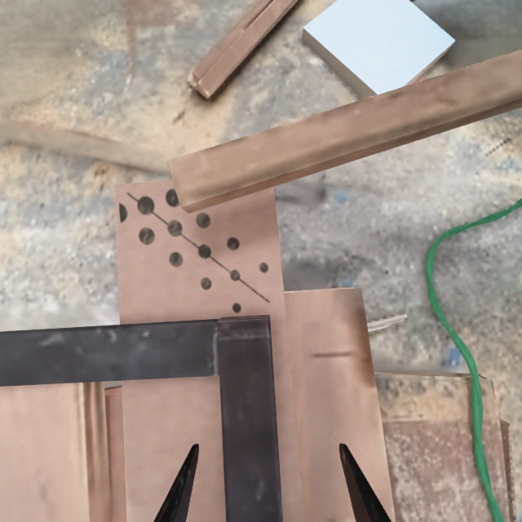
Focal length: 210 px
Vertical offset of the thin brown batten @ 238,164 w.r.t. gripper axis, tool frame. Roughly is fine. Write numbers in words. Up: twelve centimetres
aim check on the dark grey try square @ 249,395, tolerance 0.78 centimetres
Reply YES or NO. NO
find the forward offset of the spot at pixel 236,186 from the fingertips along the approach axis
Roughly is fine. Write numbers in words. Five centimetres
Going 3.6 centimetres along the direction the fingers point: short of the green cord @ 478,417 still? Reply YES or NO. YES
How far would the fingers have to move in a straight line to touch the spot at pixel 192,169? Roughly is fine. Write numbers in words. Thirteen centimetres
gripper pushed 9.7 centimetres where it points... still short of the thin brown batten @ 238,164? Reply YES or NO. NO
